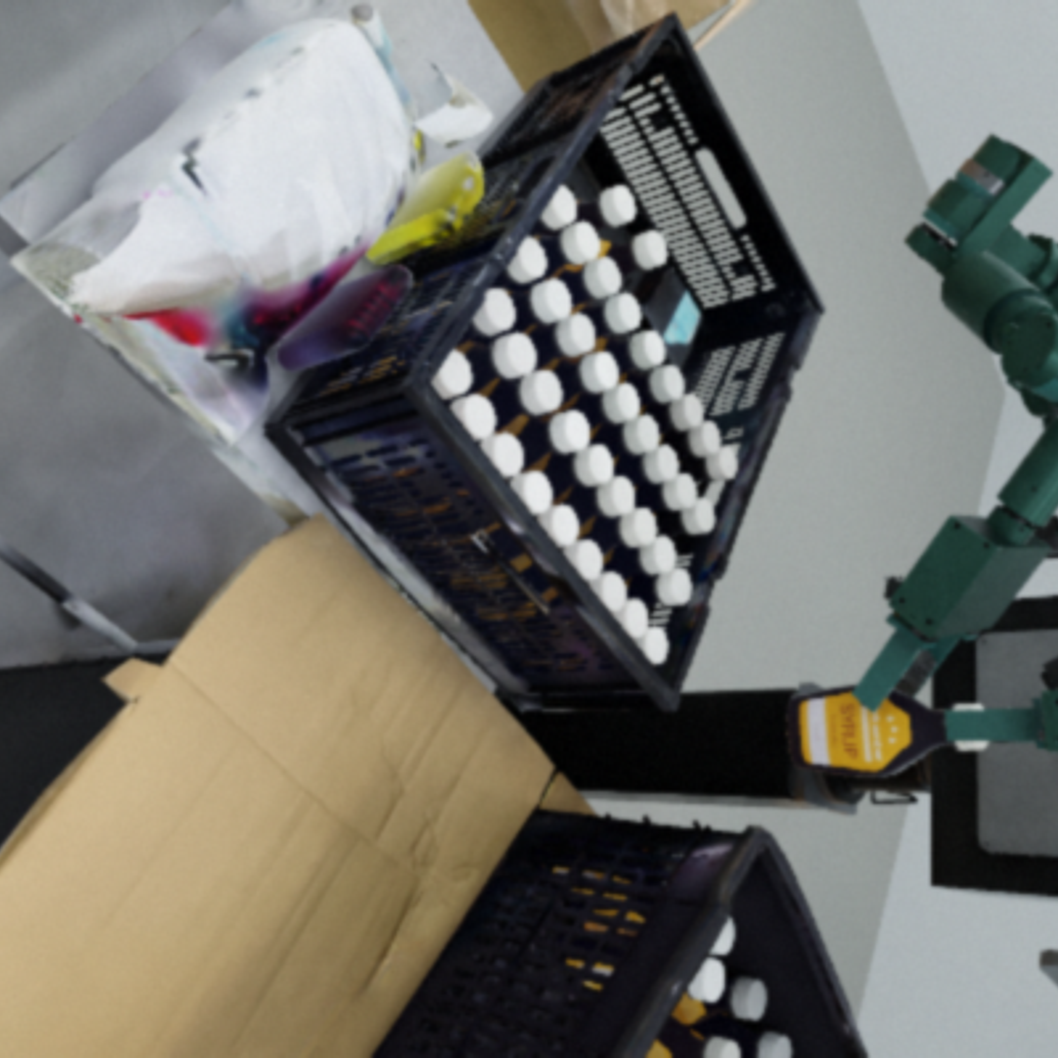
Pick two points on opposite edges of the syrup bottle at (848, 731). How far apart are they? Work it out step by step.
Real size ≈ 13.9 cm
Edge pixels: (788, 731), (946, 731)
Apparent size = 946 - 788 = 158 px
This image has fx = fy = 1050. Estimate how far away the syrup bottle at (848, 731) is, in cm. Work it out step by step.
Depth = focal length * real size / apparent size = 1050 * 13.9 / 158 = 92.4 cm
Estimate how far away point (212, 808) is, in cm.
80.8
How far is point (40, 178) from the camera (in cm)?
78.0
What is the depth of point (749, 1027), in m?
1.095
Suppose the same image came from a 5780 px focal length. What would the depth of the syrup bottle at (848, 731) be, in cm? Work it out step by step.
Depth = focal length * real size / apparent size = 5780 * 13.9 / 158 = 508.5 cm
